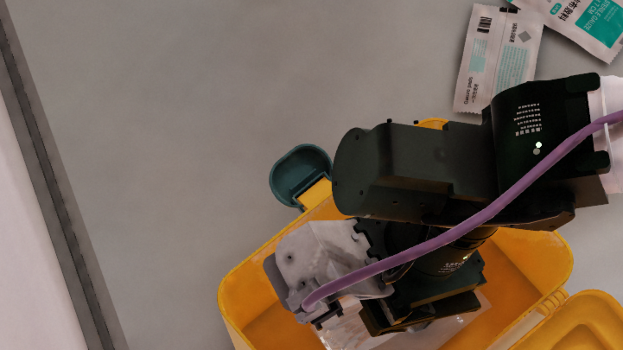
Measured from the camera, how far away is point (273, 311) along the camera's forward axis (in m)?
1.323

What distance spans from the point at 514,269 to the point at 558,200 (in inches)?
10.84

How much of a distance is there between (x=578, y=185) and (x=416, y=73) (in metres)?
0.354

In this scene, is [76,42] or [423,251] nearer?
[423,251]

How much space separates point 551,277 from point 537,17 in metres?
0.238

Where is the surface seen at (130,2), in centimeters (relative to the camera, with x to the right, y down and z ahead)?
(-14.8, -14.1, 142.2)

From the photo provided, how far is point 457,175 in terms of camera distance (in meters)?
1.090

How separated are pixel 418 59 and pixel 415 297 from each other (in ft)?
0.913

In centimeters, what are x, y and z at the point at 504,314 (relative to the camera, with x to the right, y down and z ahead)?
(14.6, 10.5, 131.6)

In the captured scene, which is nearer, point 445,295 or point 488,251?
point 445,295

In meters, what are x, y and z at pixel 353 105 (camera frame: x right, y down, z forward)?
(0.034, -0.055, 1.383)

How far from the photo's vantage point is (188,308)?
52.29 inches

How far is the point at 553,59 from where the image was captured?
1392 millimetres

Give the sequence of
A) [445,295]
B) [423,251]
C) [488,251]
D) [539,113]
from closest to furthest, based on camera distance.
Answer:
[423,251] < [539,113] < [445,295] < [488,251]

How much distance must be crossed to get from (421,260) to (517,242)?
139 millimetres

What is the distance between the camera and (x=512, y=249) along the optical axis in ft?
4.287

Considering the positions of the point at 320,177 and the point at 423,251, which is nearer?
the point at 423,251

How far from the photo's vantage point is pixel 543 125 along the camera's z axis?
41.76 inches

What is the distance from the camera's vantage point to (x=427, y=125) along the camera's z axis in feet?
4.090

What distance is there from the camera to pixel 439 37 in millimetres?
1402

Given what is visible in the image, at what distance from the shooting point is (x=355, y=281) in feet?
3.332

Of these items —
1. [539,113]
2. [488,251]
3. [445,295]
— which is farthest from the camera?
[488,251]

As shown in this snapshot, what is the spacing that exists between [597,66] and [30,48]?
0.456m
